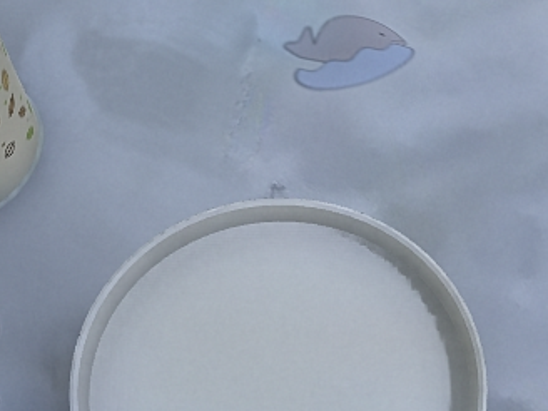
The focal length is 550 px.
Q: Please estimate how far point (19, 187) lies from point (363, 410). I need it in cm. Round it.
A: about 15 centimeters
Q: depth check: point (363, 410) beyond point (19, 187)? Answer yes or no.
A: no
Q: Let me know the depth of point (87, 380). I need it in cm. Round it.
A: about 7 centimeters
